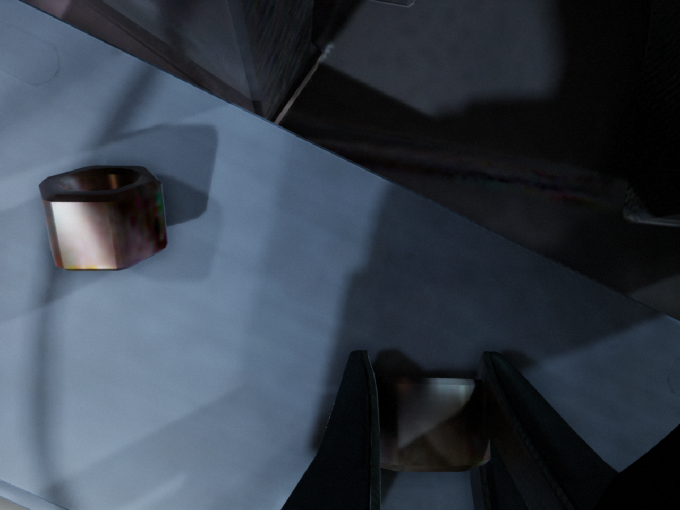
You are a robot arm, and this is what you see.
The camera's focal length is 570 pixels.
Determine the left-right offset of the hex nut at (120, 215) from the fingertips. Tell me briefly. 5 centimeters to the left, roughly.
